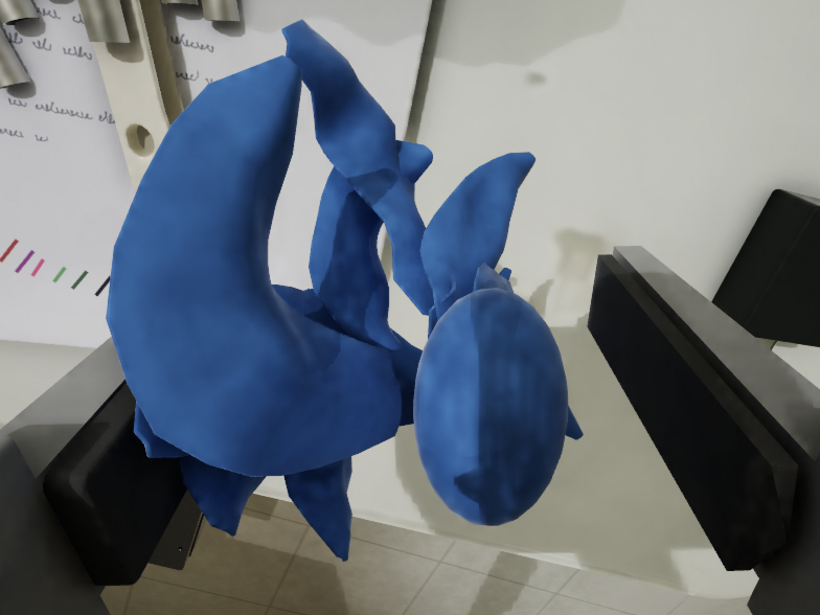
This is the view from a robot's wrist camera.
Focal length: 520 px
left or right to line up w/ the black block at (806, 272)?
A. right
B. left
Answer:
A
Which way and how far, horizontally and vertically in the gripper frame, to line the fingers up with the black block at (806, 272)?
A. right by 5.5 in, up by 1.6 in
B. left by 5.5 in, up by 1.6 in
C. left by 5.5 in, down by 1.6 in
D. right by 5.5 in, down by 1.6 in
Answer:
D
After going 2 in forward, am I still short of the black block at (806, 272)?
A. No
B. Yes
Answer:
B
